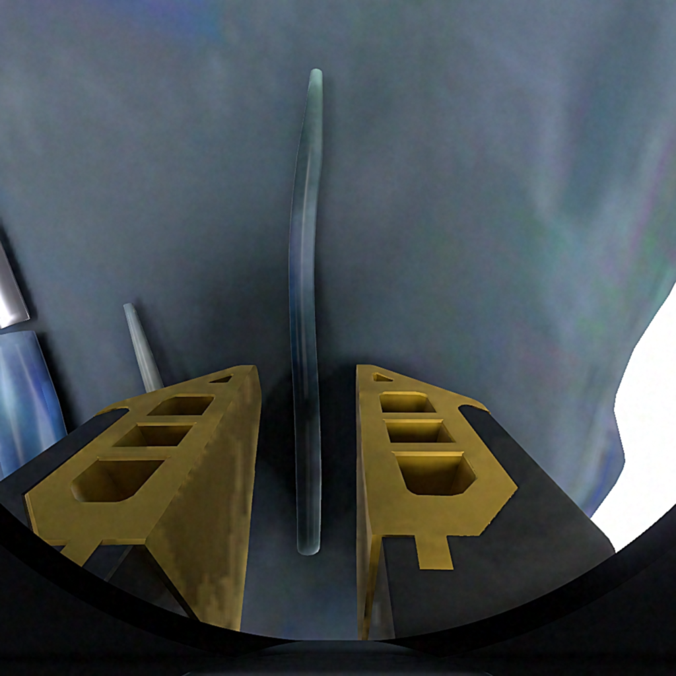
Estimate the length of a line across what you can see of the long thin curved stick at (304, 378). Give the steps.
True span ≈ 13.2 cm
Edge pixels: (303, 554), (306, 98)
Span in the image = sqrt((306 - 303)^2 + (554 - 98)^2) = 456 px
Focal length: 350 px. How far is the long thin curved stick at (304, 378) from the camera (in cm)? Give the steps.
Depth = focal length * true span / span in the image = 350 * 13.2 / 456 = 10.1 cm
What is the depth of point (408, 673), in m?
0.01
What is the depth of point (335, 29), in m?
0.10
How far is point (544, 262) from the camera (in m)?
0.11
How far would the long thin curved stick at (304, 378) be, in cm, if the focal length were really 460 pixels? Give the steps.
Depth = focal length * true span / span in the image = 460 * 13.2 / 456 = 13.3 cm
